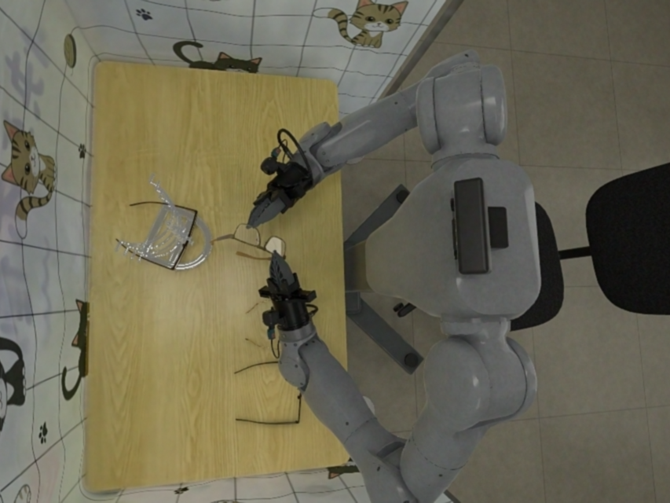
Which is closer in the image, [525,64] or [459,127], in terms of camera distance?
[459,127]

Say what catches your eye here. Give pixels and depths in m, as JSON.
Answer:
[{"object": "clear plastic display rack", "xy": [182, 229], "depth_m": 0.811}, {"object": "brown slim frame glasses", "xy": [241, 234], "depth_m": 0.799}]

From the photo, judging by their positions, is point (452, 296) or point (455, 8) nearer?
point (452, 296)

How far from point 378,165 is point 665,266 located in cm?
113.0

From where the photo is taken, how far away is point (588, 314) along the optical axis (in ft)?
6.903

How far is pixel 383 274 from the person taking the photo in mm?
830

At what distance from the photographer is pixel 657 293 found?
4.017 ft

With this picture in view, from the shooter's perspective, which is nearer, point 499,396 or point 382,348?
point 499,396

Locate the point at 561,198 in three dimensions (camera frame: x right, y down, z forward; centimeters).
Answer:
(112.8, -26.4, 214.4)

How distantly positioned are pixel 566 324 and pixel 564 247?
0.378m

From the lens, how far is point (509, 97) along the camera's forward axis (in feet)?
7.032

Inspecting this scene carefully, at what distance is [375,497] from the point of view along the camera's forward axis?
0.735m

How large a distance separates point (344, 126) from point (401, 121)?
11.9 cm

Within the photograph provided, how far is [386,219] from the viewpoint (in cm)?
178.1

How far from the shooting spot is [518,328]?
1.485m

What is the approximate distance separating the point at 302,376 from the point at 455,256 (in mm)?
507

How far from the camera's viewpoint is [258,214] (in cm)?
84.3

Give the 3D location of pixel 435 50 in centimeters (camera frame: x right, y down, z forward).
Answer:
(48.8, -97.4, 208.2)
